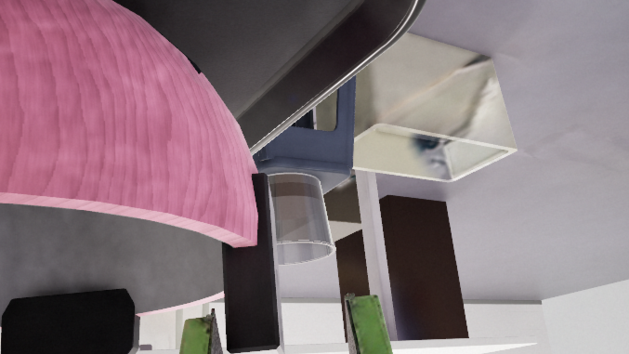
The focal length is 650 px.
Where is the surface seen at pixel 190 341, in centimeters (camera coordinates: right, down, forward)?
(-2.7, 3.6, 14.3)

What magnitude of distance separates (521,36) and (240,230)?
1.96 meters

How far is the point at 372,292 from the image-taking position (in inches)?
79.65

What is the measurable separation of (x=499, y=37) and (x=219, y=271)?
6.186 feet

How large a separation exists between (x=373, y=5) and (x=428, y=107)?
1633mm

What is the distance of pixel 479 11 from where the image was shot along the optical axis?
5.948 feet

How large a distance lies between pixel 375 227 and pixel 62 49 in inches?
76.66

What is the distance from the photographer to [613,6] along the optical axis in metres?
1.85

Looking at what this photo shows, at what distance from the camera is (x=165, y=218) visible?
13.8 centimetres

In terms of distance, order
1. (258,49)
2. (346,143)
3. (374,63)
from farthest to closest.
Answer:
(374,63) → (346,143) → (258,49)

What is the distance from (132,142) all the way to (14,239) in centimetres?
14.3

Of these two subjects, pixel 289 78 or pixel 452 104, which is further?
pixel 452 104

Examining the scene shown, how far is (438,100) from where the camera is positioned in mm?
1836

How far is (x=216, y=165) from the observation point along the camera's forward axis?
15.3cm

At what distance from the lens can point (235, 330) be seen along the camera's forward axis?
15.9 cm

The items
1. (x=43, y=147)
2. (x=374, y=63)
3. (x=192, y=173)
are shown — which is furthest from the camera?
(x=374, y=63)

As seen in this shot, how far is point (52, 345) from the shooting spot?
9.47 inches

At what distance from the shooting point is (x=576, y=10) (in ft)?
6.08

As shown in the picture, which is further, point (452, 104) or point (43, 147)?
point (452, 104)

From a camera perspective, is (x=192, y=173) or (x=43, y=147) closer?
(x=43, y=147)

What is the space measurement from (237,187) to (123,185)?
0.119 ft

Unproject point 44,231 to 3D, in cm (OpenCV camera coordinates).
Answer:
(-10.4, 2.1, 25.3)

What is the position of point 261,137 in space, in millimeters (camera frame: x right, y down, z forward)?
(-22, -17, 276)
